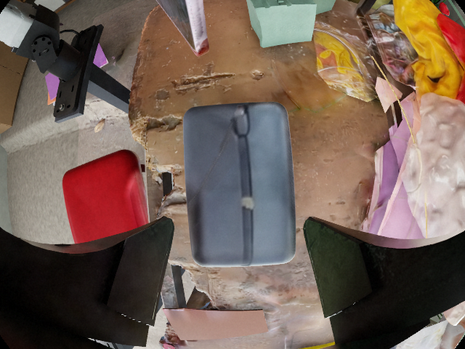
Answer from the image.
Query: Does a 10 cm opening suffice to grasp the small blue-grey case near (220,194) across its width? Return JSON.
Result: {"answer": true}
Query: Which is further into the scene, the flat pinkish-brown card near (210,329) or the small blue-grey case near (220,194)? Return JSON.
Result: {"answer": "flat pinkish-brown card"}
